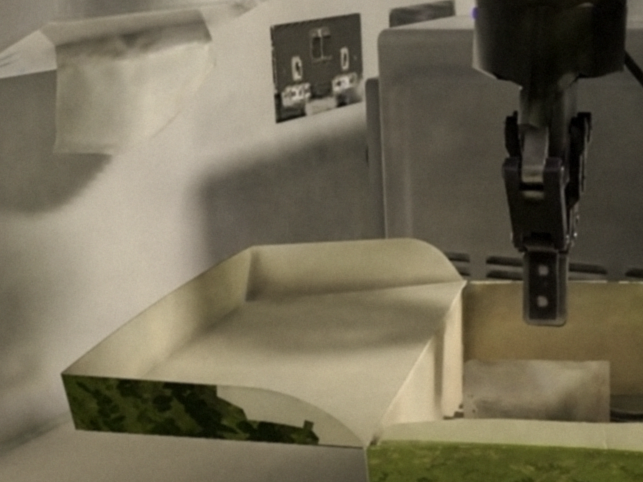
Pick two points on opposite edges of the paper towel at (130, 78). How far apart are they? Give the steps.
Actual size ≈ 7.6 cm
Opposite edges: (124, 34), (140, 147)
Apparent size = √((140 − 124)² + (147 − 34)²) = 114 px
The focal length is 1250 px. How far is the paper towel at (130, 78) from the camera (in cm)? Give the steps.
Distance from the camera = focal length × actual size / apparent size = 1250 × 7.6 / 114 = 83.3 cm
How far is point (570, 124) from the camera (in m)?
0.597
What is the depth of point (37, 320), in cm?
84.8
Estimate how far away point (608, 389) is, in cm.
64.6
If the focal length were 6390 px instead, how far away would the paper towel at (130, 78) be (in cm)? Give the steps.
Distance from the camera = focal length × actual size / apparent size = 6390 × 7.6 / 114 = 426.0 cm
